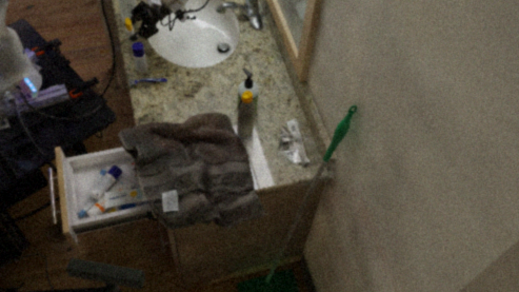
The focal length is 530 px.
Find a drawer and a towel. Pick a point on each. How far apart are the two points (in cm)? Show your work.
Drawer: at (71, 174), depth ≈ 169.0 cm
Towel: at (175, 175), depth ≈ 157.7 cm
Gap in the image plane ≈ 35.4 cm
Depth gap = 169.0 − 157.7 = 11.3 cm
Total distance = √(gap in the image plane² + depth gap²) = √(35.4² + 11.3²) = 37.2 cm
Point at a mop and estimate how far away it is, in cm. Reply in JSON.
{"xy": [279, 284], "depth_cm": 230.7}
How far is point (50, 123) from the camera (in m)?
1.83
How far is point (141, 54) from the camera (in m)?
1.76
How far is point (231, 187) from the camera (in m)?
1.61
